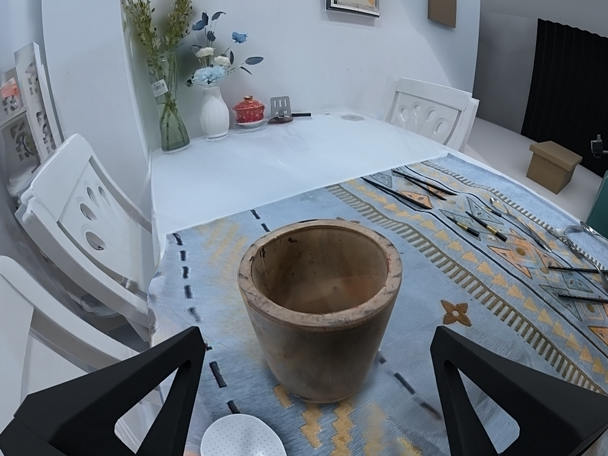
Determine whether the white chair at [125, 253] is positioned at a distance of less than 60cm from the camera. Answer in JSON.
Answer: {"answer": true}
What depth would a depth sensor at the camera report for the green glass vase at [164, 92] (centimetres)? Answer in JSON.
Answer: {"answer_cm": 63.2}
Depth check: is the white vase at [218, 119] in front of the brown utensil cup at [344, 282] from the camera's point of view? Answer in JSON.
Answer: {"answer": false}
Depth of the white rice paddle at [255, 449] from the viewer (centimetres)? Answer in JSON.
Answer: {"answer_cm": 15.5}
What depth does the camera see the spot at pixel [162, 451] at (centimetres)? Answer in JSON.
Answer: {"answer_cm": 6.4}
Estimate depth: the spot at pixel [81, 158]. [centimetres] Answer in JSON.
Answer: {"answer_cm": 39.2}
